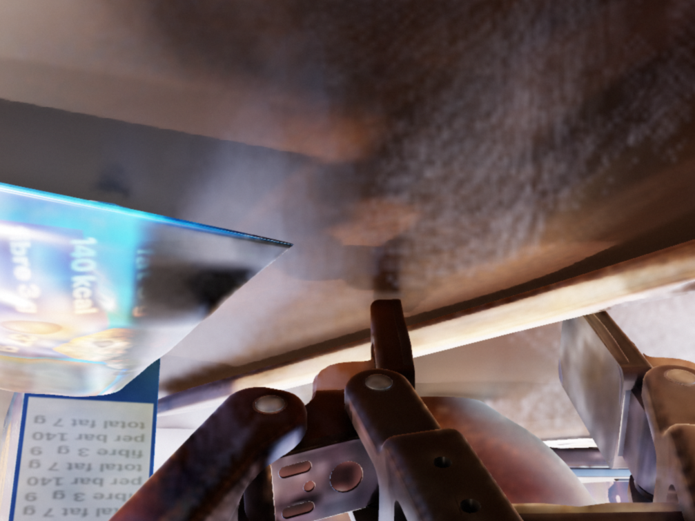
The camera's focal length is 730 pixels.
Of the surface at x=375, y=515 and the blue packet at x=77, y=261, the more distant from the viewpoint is the surface at x=375, y=515.
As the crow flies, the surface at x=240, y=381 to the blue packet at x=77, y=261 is 14.7 cm.
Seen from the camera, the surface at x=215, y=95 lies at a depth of 8.5 cm.
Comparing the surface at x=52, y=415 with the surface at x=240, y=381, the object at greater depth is the surface at x=240, y=381.
